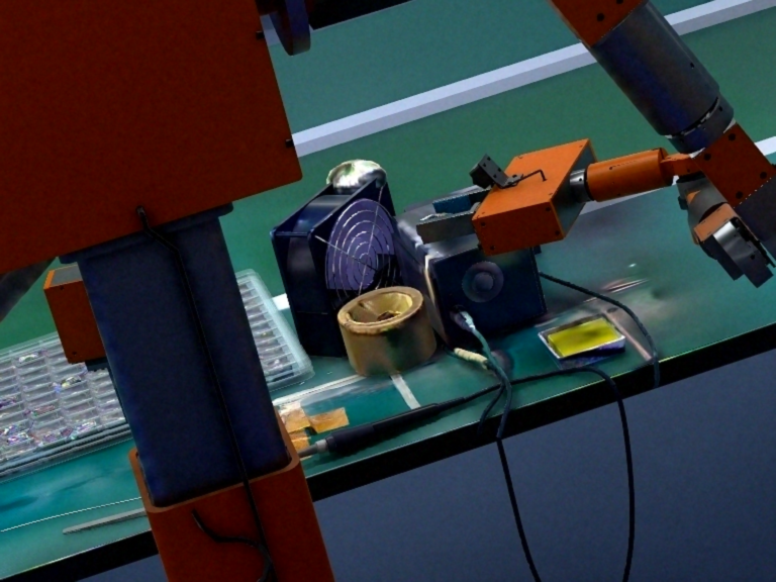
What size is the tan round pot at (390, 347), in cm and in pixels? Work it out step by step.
Actual size ≈ 9.4 cm
Opposite edges: (344, 342), (430, 319)
Size in pixels = √((430 - 344)² + (342 - 319)²) = 89 px
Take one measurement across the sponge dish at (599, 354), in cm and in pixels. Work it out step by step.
Actual size ≈ 7.7 cm
Opposite edges: (547, 353), (619, 329)
Size in pixels = √((619 - 547)² + (353 - 329)²) = 76 px
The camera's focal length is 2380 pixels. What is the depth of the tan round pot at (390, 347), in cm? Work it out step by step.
Distance from the camera = focal length × actual size / size in pixels = 2380 × 9.4 / 89 = 251.4 cm
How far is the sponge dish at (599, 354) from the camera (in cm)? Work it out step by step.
Distance from the camera = focal length × actual size / size in pixels = 2380 × 7.7 / 76 = 241.1 cm
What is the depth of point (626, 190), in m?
2.404
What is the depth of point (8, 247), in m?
1.909
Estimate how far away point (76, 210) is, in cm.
191.1
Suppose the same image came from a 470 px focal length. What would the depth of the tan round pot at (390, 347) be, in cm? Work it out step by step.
Distance from the camera = focal length × actual size / size in pixels = 470 × 9.4 / 89 = 49.6 cm
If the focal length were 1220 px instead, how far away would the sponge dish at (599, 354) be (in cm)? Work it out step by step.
Distance from the camera = focal length × actual size / size in pixels = 1220 × 7.7 / 76 = 123.6 cm
